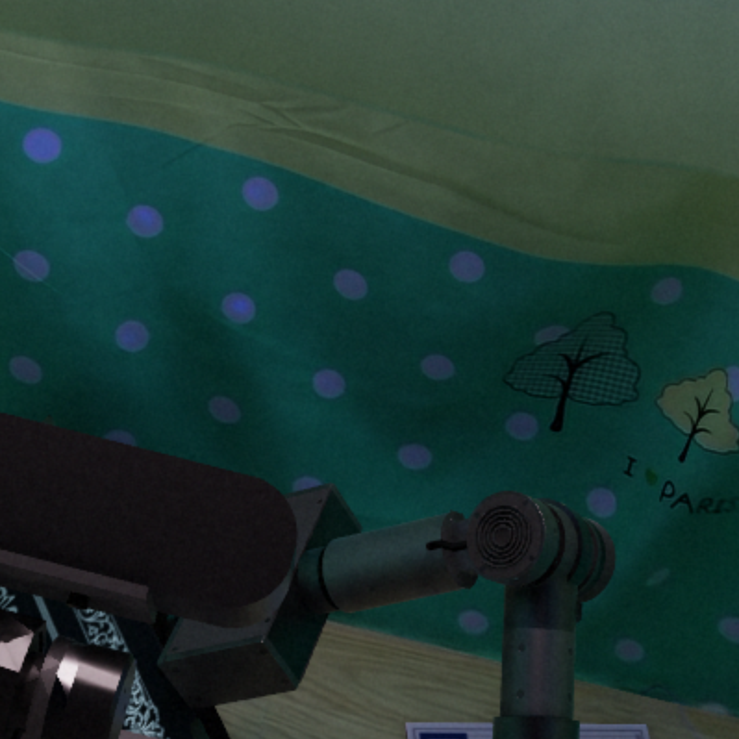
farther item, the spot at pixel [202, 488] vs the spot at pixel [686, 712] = spot at pixel [686, 712]
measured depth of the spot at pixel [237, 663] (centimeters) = 112.2
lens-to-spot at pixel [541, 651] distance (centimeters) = 109.5
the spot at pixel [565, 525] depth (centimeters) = 110.7
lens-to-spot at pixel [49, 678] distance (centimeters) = 55.3
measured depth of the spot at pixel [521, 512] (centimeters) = 108.7
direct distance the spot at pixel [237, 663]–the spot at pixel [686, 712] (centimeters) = 56.3
